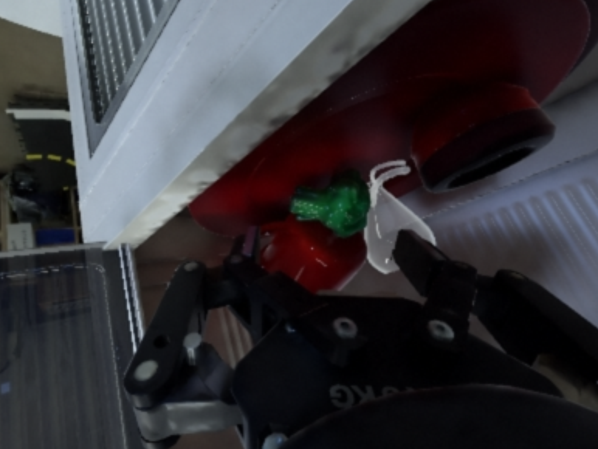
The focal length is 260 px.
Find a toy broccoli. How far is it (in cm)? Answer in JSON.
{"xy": [346, 220], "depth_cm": 19.2}
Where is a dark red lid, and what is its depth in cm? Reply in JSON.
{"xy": [510, 129], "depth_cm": 13.0}
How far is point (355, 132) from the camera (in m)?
0.17
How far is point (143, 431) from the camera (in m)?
0.07
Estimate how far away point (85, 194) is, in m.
0.16
